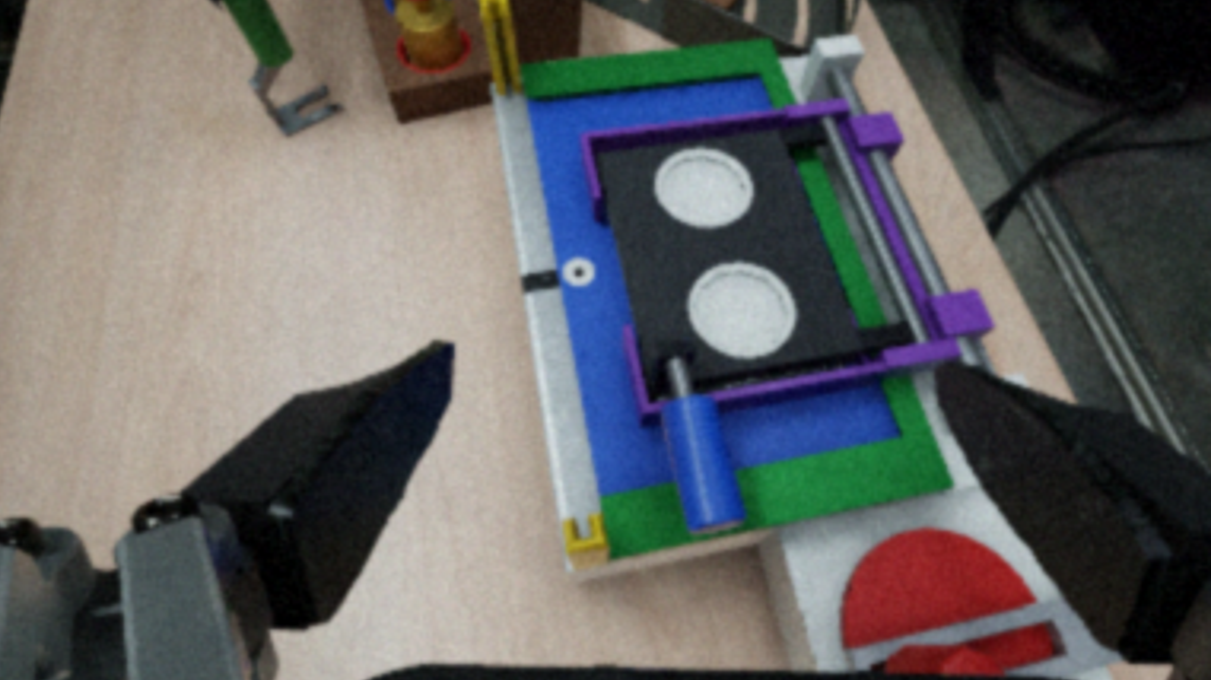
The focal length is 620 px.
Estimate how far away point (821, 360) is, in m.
0.267
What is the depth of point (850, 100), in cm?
33.0
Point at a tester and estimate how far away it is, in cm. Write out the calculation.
Location: (770, 303)
Edge pixels: (537, 385), (991, 314)
Apparent span = sqrt((991 - 537)^2 + (385 - 314)^2) = 460 px
True span ≈ 20.4 cm
Distance = focal length * true span / apparent span = 620 * 20.4 / 460 = 27.5 cm
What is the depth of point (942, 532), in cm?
26.4
